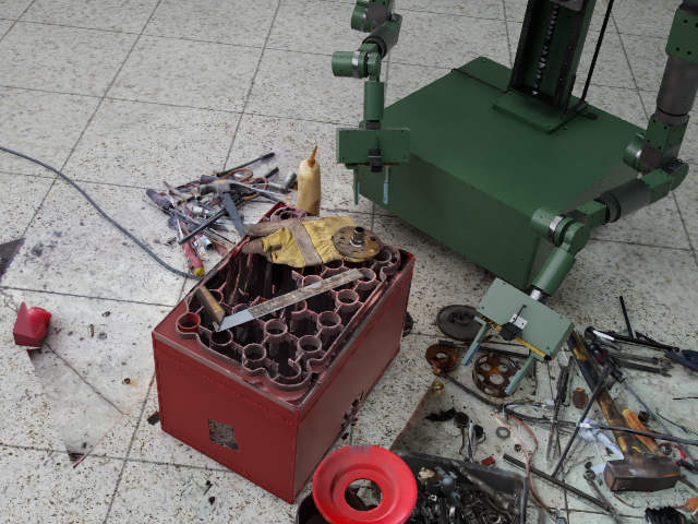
depth check: the yellow work glove seen at (x=304, y=236) vs the red ring seen at (x=362, y=461), which is farther
The yellow work glove is further.
Hey, which is nearer the camera, the hammer seen at (x=627, y=475) or the rusty holed disc seen at (x=492, y=360)?
The closer one is the hammer.
Compute the depth of the spot at pixel (x=37, y=165) in camera coordinates. I need it in m.
2.20 meters.
Where along the depth axis is the spot at pixel (x=308, y=115), counting from the camera (m)?
It's roughly 2.48 meters from the lens.
is the camera less than 6 meters away from the spot at pixel (x=67, y=32)
Yes or no?
yes
How far is the spot at pixel (x=413, y=310) from where the picture was taken (m)?
The camera is 1.91 meters from the spot at pixel (x=413, y=310).
Where along the depth axis is the spot at pixel (x=395, y=186), counting from the camera (m)?
About 2.02 meters.
